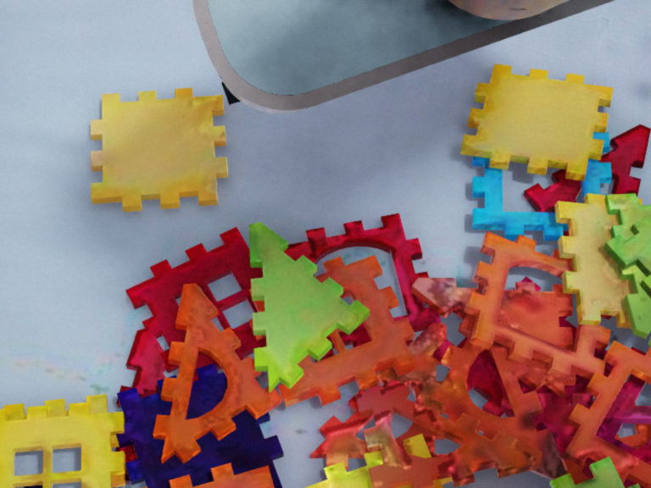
Operator: What distance separates the spot at pixel [578, 453] from the camera?
(A) 47.5 cm
(B) 98.4 cm
(C) 141.7 cm
(D) 68.4 cm
Robot: (A)
Operator: What distance separates the spot at pixel [479, 113] from the camera?
(A) 55.1 cm
(B) 119.6 cm
Robot: (A)
Operator: What distance separates the spot at pixel [504, 258] from the camera?
(A) 209.1 cm
(B) 103.4 cm
(C) 51.1 cm
Robot: (C)
